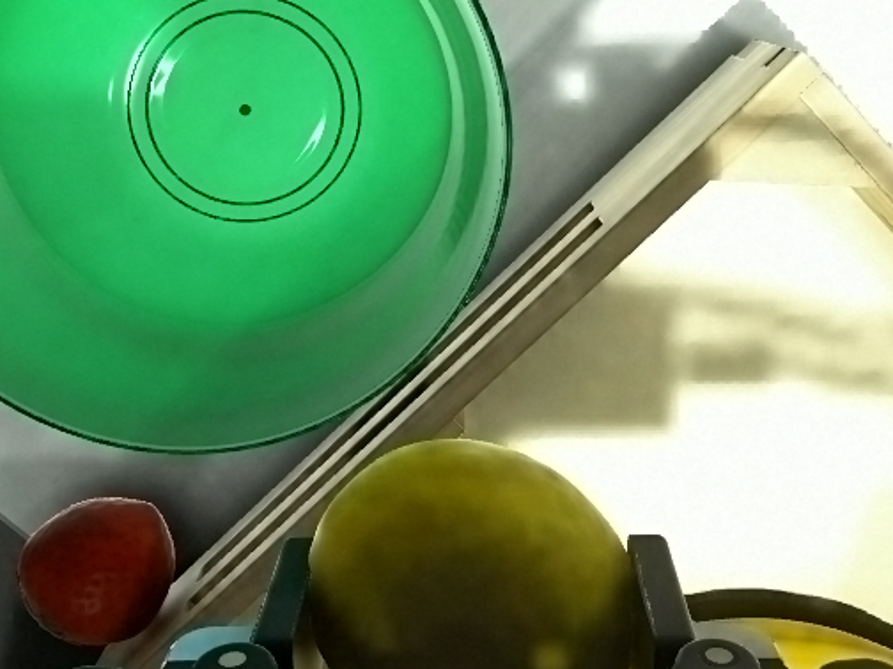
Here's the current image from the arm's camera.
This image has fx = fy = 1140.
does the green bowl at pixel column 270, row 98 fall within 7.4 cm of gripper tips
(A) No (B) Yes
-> (A) No
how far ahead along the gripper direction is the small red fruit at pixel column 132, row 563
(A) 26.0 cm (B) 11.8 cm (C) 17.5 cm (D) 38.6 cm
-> (B) 11.8 cm
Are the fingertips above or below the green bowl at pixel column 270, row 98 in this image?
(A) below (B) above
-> (A) below
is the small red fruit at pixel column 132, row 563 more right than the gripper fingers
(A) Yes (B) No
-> (B) No
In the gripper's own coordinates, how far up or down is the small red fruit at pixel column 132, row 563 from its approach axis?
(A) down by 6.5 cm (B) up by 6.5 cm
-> (A) down by 6.5 cm
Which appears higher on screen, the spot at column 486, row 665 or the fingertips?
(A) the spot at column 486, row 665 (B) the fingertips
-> (B) the fingertips
